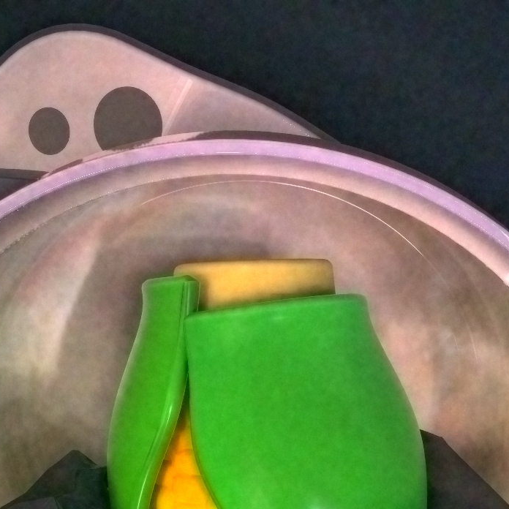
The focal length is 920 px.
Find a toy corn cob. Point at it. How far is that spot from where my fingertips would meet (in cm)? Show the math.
Where the fingertips would meet: pixel (252, 458), depth ≈ 15.4 cm
Toy corn cob: pixel (303, 449), depth ≈ 12.1 cm
Forward = object depth - fingertip depth = 12.1 - 15.4 = -3.3 cm
Right of the fingertips ≈ 0.8 cm
Down from the fingertips ≈ -0.5 cm
Distance = sqrt(forward^2 + right^2 + down^2) = sqrt((-3.3)^2 + 0.8^2 + (-0.5)^2) = 3.4 cm
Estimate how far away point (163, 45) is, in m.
0.193
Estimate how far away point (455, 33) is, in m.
0.192
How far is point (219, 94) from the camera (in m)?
0.165
